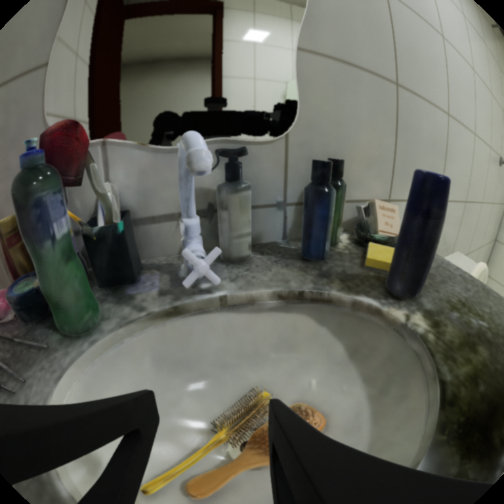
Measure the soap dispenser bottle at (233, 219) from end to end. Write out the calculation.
Actual size ≈ 12.1 cm
Endpoints: (233, 181), (233, 263)
Size in the image = 263 - 181 = 82 px
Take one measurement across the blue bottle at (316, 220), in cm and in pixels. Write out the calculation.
Actual size ≈ 4.6 cm
Endpoints: (302, 220), (332, 222)
Size in the image = √((332 - 302)² + (222 - 220)²) = 30 px
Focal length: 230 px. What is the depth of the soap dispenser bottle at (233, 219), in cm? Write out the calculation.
Depth = focal length · actual size / size in the image = 230 · 12.1 / 82 = 33.9 cm
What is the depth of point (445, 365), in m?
0.157
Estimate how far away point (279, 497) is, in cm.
3.3
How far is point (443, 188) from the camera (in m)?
0.191
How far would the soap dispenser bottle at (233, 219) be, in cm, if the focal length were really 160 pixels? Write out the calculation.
Depth = focal length · actual size / size in the image = 160 · 12.1 / 82 = 23.6 cm
